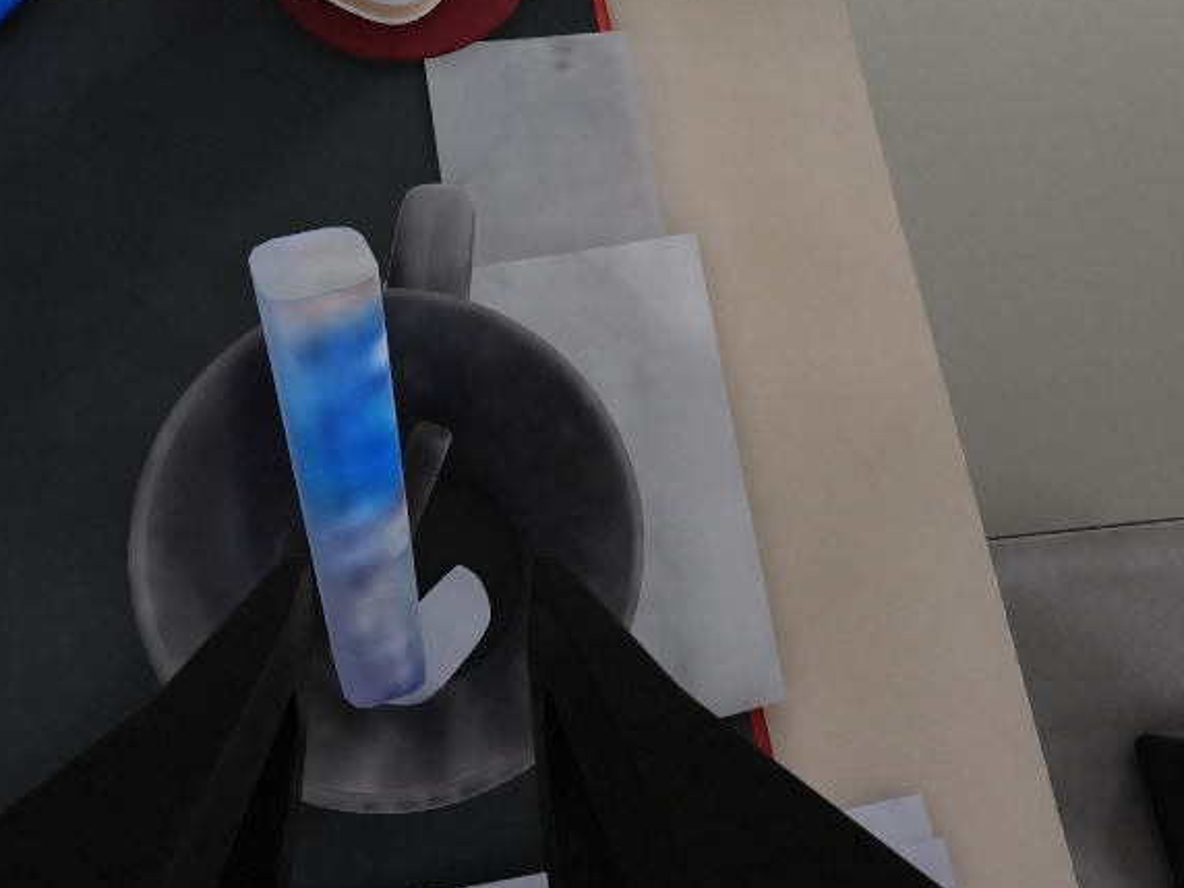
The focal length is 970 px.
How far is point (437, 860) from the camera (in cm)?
23.4
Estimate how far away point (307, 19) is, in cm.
30.2
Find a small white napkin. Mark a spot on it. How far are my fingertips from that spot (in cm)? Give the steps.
Where the fingertips would meet: at (421, 596), depth ~ 11.4 cm
Small white napkin: at (543, 176), depth ~ 29.0 cm
Ahead = object depth - fingertip depth = 29.0 - 11.4 = 17.6 cm
Right of the fingertips ~ 3.0 cm
Down from the fingertips ~ -7.7 cm
Distance = sqrt(ahead**2 + right**2 + down**2) = sqrt(17.6**2 + 3.0**2 + (-7.7)**2) = 19.4 cm
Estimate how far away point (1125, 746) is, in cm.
75.7
